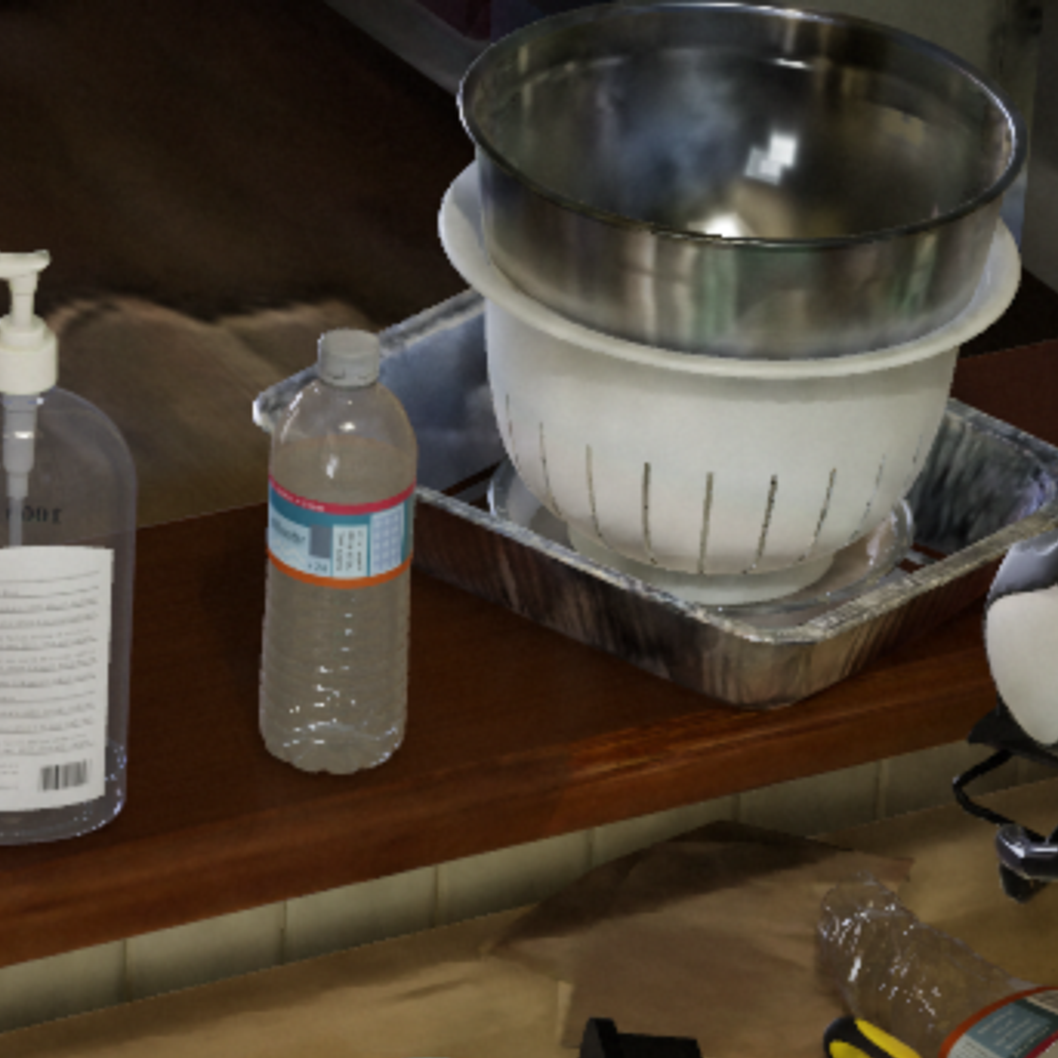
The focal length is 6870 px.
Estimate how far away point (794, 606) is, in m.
3.11
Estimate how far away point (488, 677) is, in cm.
309.1
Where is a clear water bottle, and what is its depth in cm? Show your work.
Location: (347, 584)
Endpoints: (268, 571), (409, 577)
Size in the image = √((409 - 268)² + (577 - 571)²) = 141 px
Real size ≈ 6.1 cm
Depth = focal length × real size / size in the image = 6870 × 6.1 / 141 = 297.2 cm
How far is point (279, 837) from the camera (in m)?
2.96
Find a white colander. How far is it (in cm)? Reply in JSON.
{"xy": [670, 476], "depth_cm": 306.8}
